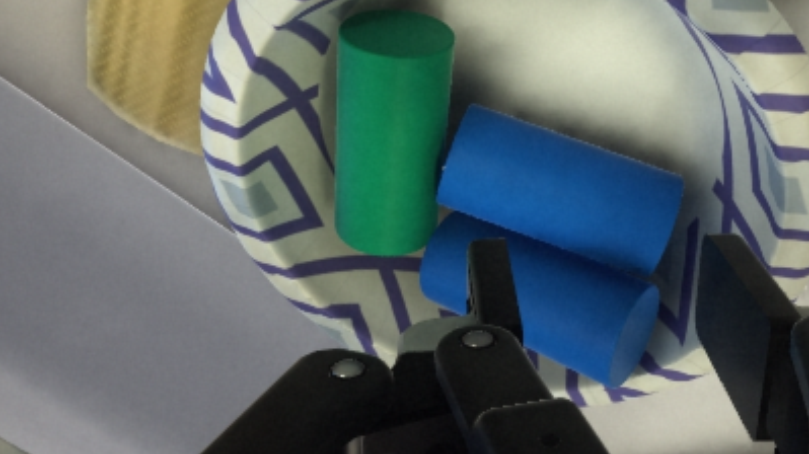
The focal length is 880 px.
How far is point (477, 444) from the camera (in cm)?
10.1
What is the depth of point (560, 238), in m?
0.223
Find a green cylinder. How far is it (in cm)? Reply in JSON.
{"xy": [384, 65], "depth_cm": 20.2}
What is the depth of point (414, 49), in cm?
20.5
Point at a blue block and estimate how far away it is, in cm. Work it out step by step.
Position in the image: (489, 163)
Endpoints: (450, 152), (672, 229)
Span in the image = √((672 − 450)² + (229 − 152)²) = 235 px
Actual span ≈ 5.8 cm
Distance from the camera = focal length × actual span / span in the image = 880 × 5.8 / 235 = 21.7 cm
